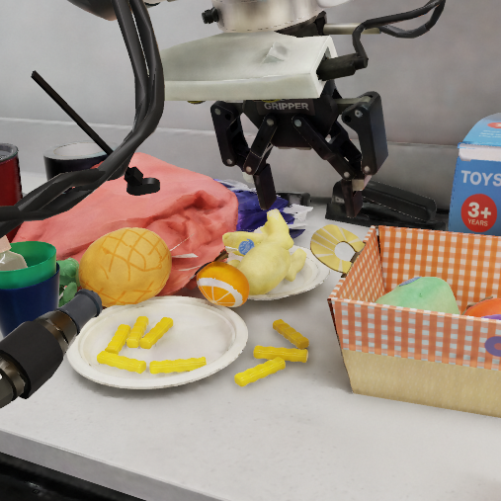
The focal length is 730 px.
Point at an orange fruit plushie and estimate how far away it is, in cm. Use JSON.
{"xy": [211, 277], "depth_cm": 74.5}
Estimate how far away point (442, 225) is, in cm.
96.6
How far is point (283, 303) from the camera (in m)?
0.815
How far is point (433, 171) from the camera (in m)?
1.000
